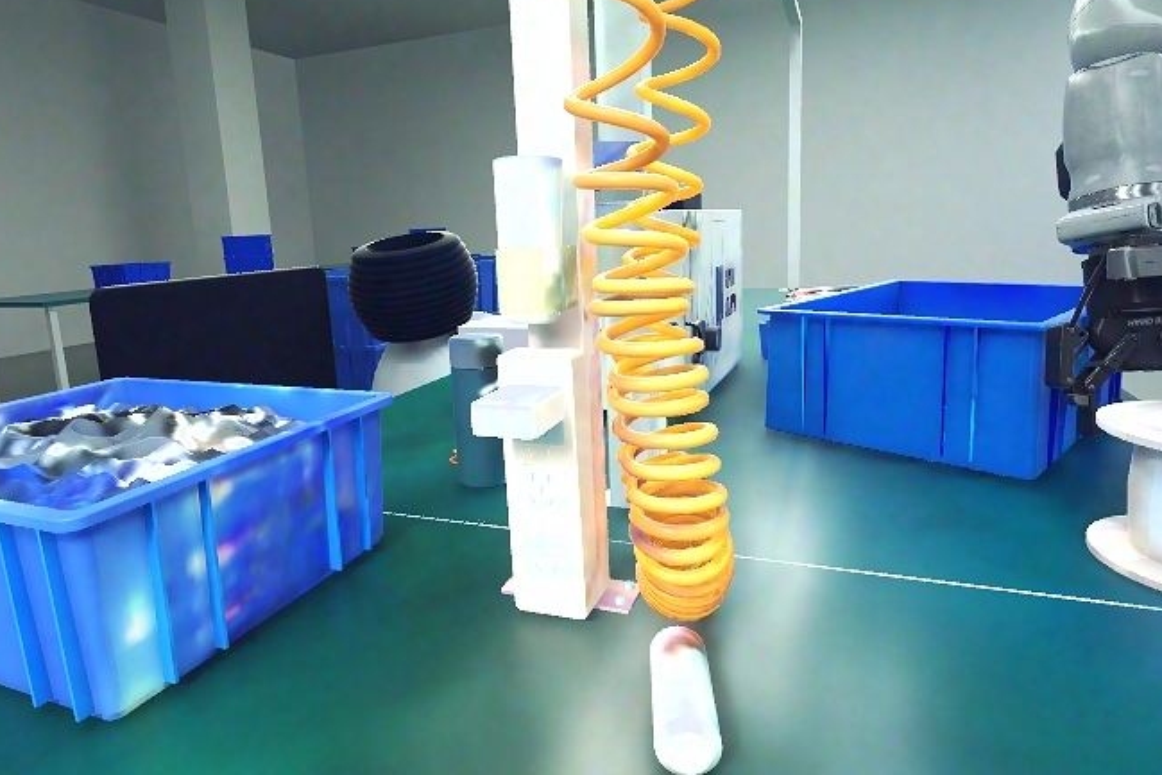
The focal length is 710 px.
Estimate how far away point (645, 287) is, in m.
0.396
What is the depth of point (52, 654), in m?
0.440
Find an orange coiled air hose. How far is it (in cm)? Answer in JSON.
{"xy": [666, 491], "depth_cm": 46.2}
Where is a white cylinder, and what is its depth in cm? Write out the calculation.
Pixel: (681, 675)
Edge pixels: (651, 702), (714, 699)
Span in the image = sqrt((714 - 651)^2 + (702 - 699)^2) = 63 px
Actual span: about 3.4 cm
Distance from the camera = focal length * actual span / span in the image = 710 * 3.4 / 63 = 38.3 cm
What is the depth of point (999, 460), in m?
0.755
